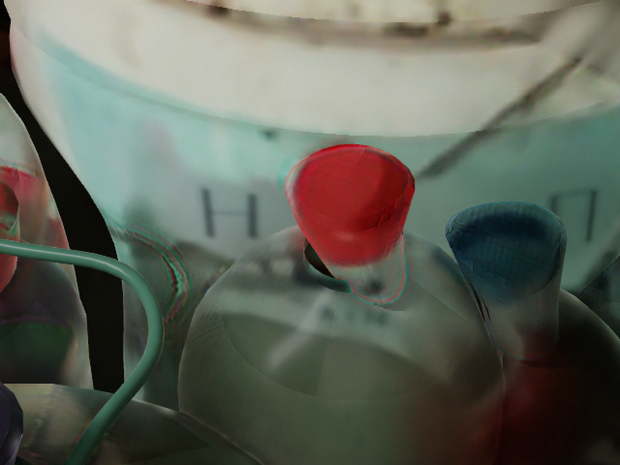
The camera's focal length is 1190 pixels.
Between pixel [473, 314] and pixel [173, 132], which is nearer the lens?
Of pixel [473, 314] and pixel [173, 132], the one nearer the lens is pixel [473, 314].
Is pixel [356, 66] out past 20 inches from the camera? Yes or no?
no
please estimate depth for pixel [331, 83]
Pixel [331, 83] lies at roughly 13 inches from the camera.
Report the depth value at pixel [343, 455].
Pixel [343, 455] has a depth from the camera of 11 inches.
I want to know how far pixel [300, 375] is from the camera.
The distance from the camera to pixel [300, 375] is 11 inches.
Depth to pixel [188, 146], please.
Pixel [188, 146] sits 15 inches from the camera.
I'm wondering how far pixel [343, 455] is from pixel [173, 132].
Pixel [343, 455] lies at a distance from pixel [173, 132] of about 5 inches.
